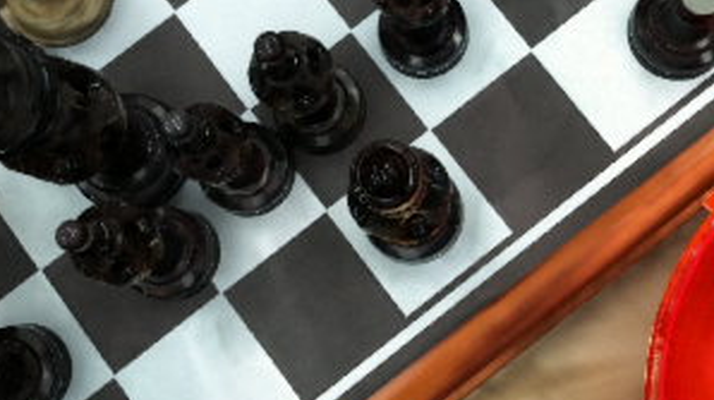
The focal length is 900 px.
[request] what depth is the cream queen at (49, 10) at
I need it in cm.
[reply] The depth of the cream queen at (49, 10) is 27.9 centimeters.
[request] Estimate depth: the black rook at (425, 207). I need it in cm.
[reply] In camera coordinates, the black rook at (425, 207) has a depth of 21.3 centimeters.
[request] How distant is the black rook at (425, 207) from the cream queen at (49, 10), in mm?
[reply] The cream queen at (49, 10) and the black rook at (425, 207) sit about 139 millimeters from each other.
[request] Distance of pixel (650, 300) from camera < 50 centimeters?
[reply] yep
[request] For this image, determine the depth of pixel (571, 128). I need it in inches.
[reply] Looking through the camera, pixel (571, 128) is about 10.5 inches away.
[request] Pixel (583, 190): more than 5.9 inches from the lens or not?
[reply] yep
